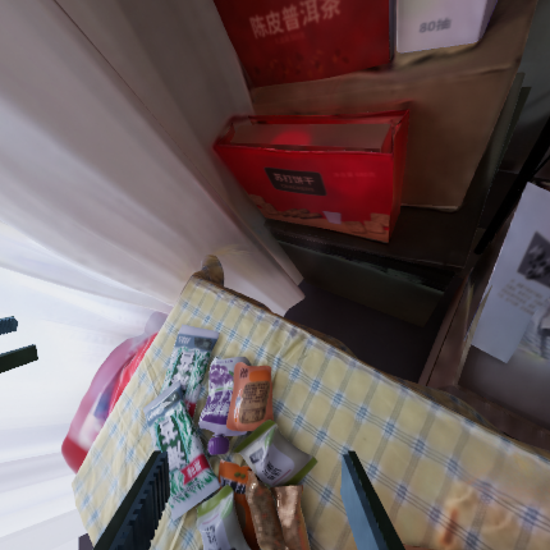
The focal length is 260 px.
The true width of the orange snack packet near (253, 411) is 5.4 cm.
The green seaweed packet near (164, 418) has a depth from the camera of 37.3 cm.
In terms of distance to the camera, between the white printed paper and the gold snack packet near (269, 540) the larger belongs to the white printed paper.
